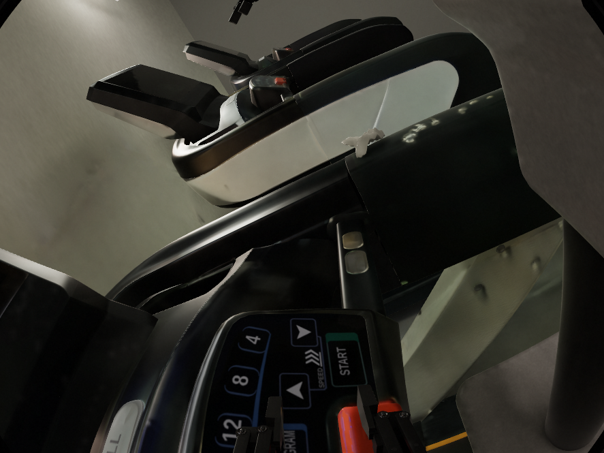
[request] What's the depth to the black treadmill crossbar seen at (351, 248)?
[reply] It's roughly 425 mm from the lens.
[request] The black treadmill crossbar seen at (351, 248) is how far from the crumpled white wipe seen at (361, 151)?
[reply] I get 156 mm.
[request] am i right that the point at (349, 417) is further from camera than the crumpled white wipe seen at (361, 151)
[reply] No
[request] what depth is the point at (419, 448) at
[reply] The depth is 131 mm.
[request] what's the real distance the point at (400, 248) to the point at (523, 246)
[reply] Straight line: 256 mm.
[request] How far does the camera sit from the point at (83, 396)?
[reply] The camera is 303 mm from the point at (83, 396).
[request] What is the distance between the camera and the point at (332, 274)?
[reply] It's 515 mm away.
